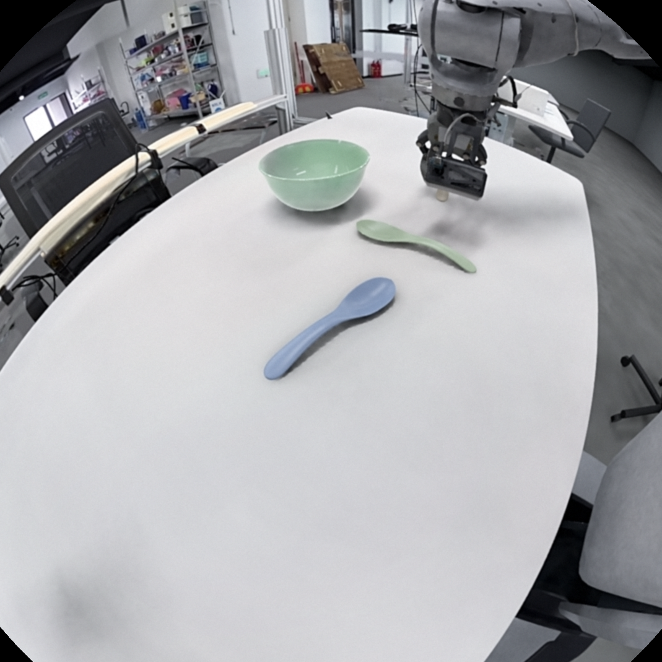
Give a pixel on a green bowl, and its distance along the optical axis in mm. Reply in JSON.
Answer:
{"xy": [317, 166], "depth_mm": 431}

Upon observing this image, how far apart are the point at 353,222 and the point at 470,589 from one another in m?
0.420

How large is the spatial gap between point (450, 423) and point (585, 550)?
19.5 centimetres

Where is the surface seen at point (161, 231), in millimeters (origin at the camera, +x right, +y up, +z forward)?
(-274, 166, 413)

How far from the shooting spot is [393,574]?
0.162 meters

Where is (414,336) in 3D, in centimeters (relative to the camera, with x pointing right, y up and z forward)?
(8.0, -0.5, 27.7)

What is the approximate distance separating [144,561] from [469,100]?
554 mm

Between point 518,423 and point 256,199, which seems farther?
point 256,199

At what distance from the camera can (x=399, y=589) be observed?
0.155 metres

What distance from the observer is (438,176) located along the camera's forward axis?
0.286m

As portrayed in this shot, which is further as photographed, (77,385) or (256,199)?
(256,199)

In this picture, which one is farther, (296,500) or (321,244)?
(321,244)

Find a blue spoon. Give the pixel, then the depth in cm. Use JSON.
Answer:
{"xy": [368, 300], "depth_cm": 30.2}

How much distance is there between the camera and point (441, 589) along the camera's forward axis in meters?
0.151

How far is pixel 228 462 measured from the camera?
21.7 centimetres

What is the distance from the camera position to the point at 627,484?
0.133 m

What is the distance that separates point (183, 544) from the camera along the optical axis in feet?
0.578

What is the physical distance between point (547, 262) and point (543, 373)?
0.189 meters

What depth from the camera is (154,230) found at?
0.419 meters

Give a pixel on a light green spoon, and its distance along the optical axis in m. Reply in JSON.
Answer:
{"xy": [396, 233], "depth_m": 0.356}
